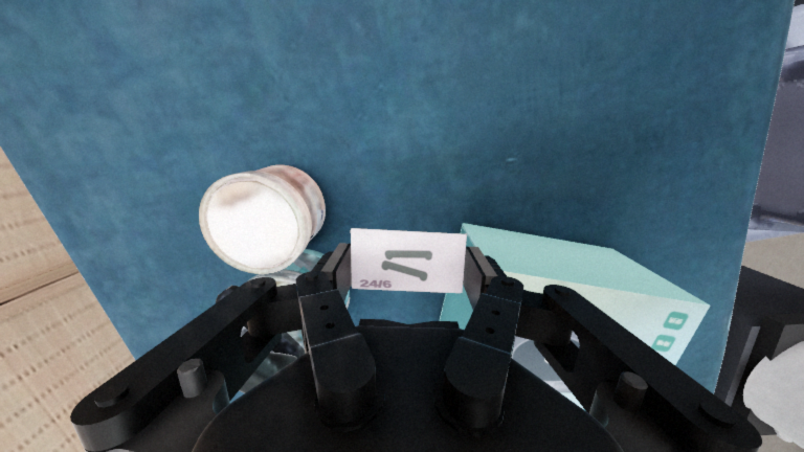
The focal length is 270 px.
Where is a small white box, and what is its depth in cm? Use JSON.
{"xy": [391, 254], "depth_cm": 13.8}
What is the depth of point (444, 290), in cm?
14.4
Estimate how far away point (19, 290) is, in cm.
57.1
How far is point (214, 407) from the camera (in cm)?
6.5
